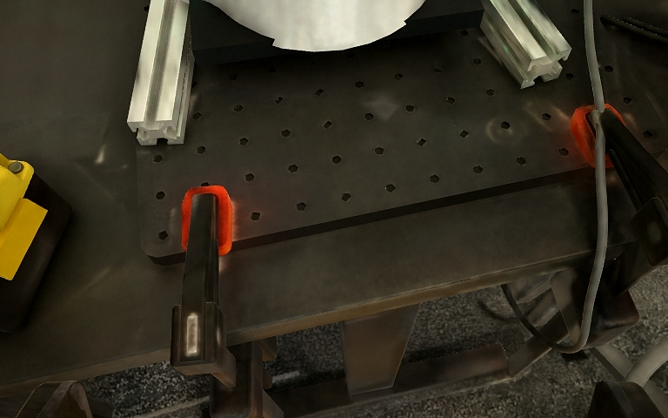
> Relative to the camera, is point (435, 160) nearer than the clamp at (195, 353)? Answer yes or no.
No.
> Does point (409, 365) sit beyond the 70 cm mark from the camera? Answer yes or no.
Yes.
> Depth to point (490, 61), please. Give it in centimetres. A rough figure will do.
It's about 34 cm away.
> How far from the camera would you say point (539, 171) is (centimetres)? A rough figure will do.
30 cm, roughly.
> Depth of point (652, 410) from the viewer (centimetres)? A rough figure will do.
It's about 8 cm away.
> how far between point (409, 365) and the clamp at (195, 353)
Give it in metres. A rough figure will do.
The distance is about 0.89 m.
